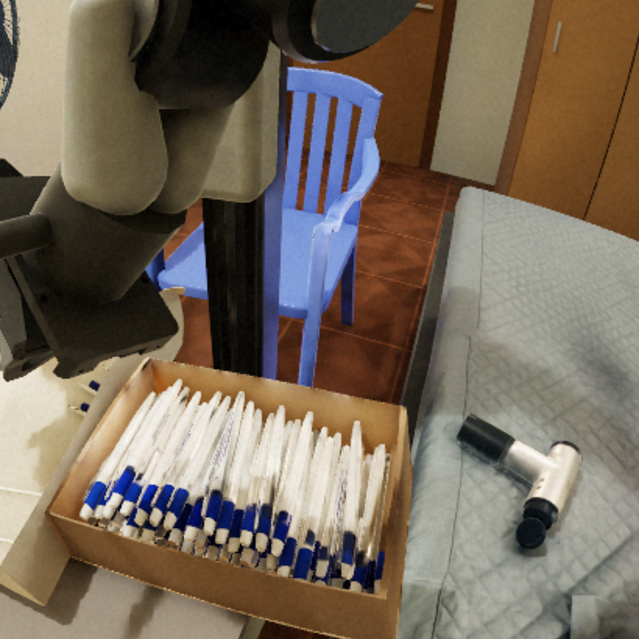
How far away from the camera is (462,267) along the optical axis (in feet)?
4.080

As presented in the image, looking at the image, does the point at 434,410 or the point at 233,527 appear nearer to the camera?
the point at 233,527

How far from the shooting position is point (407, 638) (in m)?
0.534

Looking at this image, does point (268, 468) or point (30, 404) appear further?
point (30, 404)

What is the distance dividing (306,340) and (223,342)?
28.3 cm

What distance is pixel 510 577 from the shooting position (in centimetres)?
60.8

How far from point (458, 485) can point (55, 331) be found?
68.1cm

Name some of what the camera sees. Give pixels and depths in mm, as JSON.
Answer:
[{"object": "blue plastic chair", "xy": [309, 284], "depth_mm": 1085}, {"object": "finished pen", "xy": [176, 435], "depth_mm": 385}]

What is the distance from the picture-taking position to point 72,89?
0.143 meters

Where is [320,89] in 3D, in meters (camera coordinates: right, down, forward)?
(0.012, -0.640, 1.329)

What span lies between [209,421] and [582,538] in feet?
2.007

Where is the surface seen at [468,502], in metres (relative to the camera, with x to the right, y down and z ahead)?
(0.226, 0.265, 0.705)

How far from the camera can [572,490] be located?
0.732m

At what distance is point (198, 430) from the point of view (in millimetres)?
387

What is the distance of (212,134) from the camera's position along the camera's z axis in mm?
189

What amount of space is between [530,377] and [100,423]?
2.691 feet

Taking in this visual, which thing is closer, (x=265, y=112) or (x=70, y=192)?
(x=70, y=192)

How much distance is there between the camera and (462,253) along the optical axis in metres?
1.305
